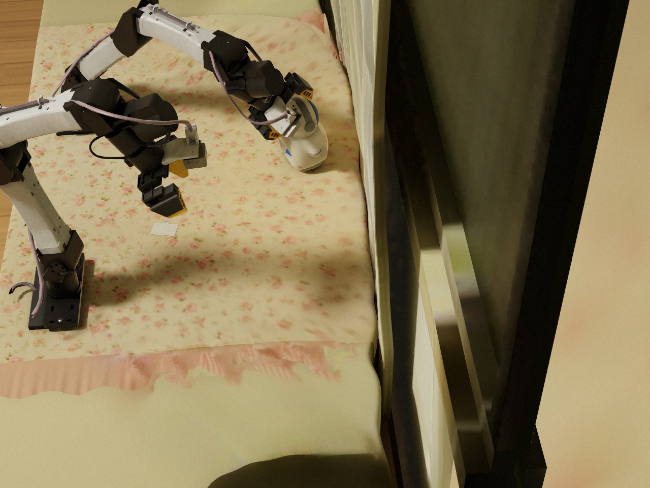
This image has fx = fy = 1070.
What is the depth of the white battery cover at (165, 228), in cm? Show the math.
Physical size ≈ 5.6 cm
Opposite edges: (152, 227), (177, 229)
Size in the image = √((177 − 152)² + (229 − 227)²) = 25 px
Distance = focal length × physical size / size in the image = 1070 × 5.6 / 25 = 239.7 cm
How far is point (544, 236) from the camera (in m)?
1.22
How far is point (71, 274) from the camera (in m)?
2.13
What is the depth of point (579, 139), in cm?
111.9
